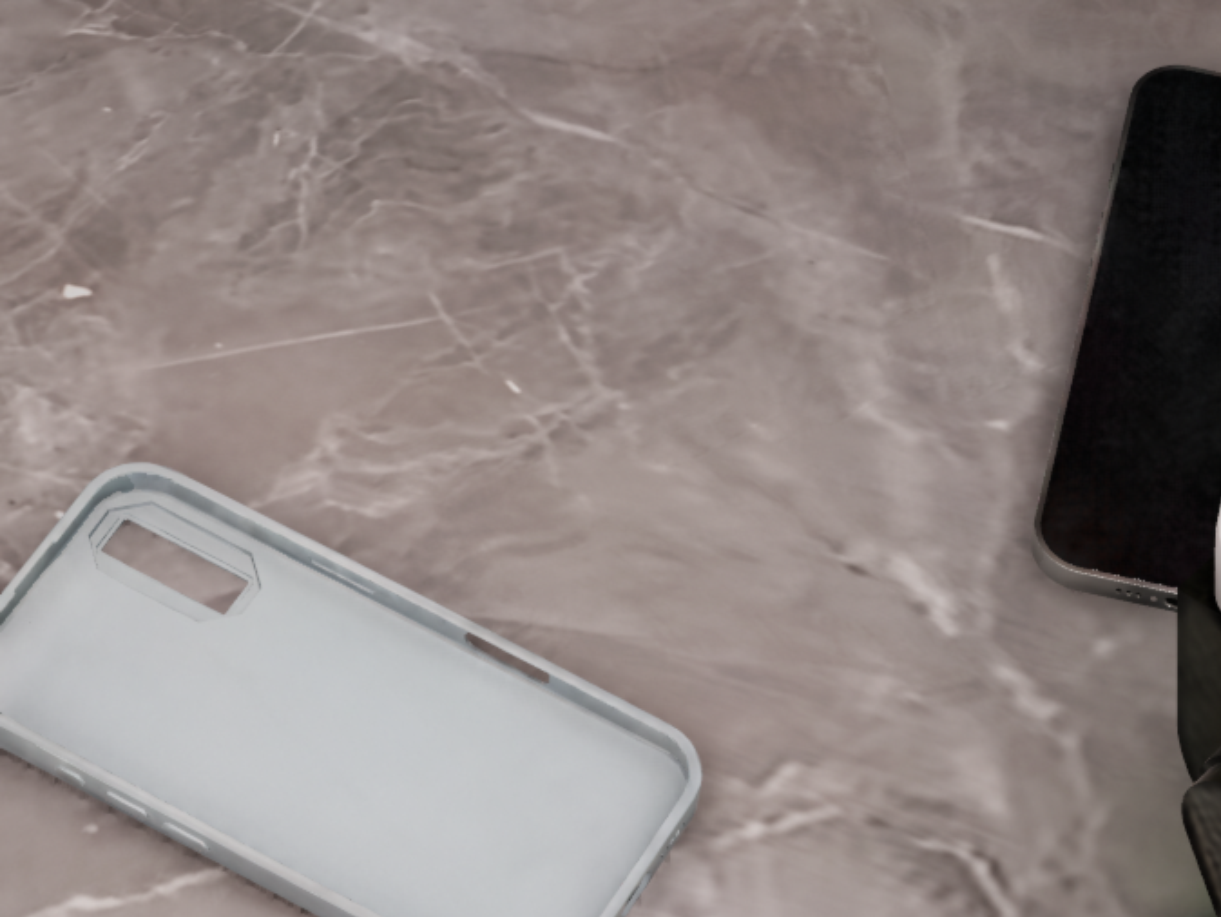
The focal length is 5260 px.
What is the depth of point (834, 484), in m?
1.164
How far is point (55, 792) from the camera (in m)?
1.104
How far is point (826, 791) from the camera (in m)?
1.117
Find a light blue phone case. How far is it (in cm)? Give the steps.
Pixel: (167, 700)
Edges: (20, 569), (639, 897)
Span in pixels = √((639 - 20)² + (897 - 569)²) = 701 px
Real span ≈ 15.5 cm
Depth = focal length · real span / span in pixels = 5260 · 15.5 / 701 = 116.3 cm
